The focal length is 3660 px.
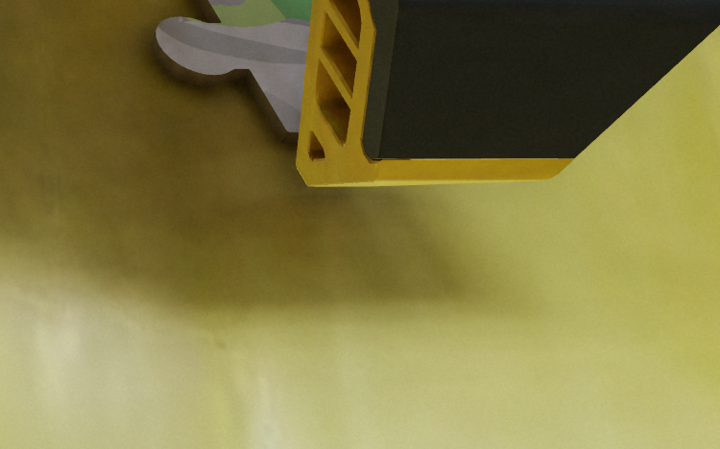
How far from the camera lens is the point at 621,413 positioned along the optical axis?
1.843ft

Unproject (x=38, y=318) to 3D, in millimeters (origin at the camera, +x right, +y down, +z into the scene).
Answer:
(-46, 13, 525)

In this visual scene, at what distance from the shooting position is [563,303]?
1.893ft

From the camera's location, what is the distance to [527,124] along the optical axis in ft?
1.77

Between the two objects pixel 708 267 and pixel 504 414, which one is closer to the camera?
pixel 504 414

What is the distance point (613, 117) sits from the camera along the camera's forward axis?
0.55 meters

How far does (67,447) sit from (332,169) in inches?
2.71

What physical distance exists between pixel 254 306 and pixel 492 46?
0.06 meters

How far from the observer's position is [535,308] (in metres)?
0.57

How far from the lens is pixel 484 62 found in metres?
0.52

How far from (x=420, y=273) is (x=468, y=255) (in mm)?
12

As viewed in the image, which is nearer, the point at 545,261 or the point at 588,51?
the point at 588,51

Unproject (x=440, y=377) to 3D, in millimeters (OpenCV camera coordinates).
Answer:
(12, 23, 551)

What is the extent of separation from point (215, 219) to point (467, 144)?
4.5 centimetres

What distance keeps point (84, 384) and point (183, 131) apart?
0.07 metres

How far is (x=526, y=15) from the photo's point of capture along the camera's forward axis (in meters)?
0.52

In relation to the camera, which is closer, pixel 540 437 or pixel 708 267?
pixel 540 437

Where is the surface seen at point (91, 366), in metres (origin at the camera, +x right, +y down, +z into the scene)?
(-0.038, 0.020, 0.522)

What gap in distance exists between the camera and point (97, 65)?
22.66 inches

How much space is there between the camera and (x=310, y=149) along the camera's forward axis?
1.834 feet

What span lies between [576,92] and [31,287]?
0.09 meters
